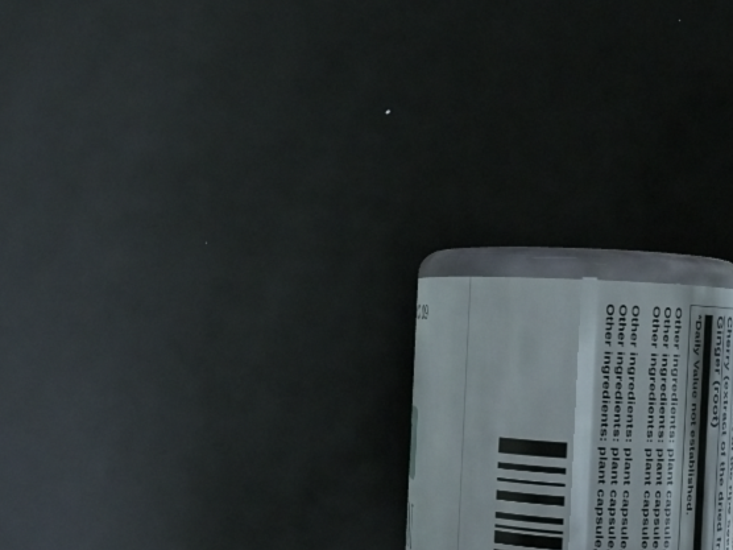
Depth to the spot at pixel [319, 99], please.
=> about 214 mm
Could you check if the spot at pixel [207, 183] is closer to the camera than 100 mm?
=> no
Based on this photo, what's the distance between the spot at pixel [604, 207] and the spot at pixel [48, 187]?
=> about 98 mm
